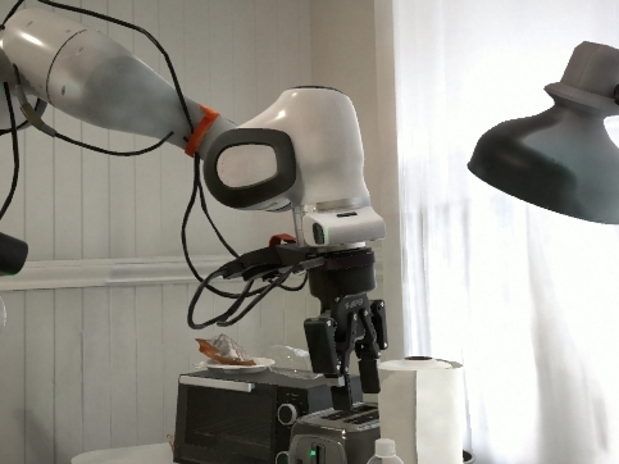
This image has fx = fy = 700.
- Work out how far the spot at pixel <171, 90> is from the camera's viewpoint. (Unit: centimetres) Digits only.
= 87
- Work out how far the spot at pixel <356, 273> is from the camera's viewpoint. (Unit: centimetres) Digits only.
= 75
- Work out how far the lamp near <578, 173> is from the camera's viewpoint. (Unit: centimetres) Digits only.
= 79
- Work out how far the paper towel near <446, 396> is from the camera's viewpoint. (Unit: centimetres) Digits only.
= 105
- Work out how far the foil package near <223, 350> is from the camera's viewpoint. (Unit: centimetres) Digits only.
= 168
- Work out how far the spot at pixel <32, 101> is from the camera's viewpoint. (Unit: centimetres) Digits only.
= 92
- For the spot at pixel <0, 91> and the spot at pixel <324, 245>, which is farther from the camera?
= spot at pixel <0, 91>
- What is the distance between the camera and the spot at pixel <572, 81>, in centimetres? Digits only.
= 83
